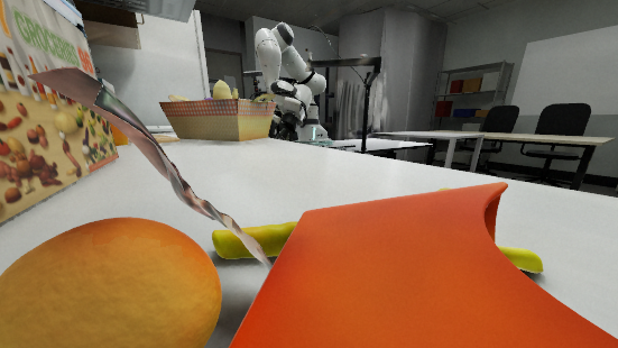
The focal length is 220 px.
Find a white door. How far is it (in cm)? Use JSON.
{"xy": [200, 43], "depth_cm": 175.3}
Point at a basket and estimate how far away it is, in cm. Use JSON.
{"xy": [249, 120], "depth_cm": 57.8}
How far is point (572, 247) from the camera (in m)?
0.106
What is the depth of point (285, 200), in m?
0.166
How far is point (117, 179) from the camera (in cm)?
22.3
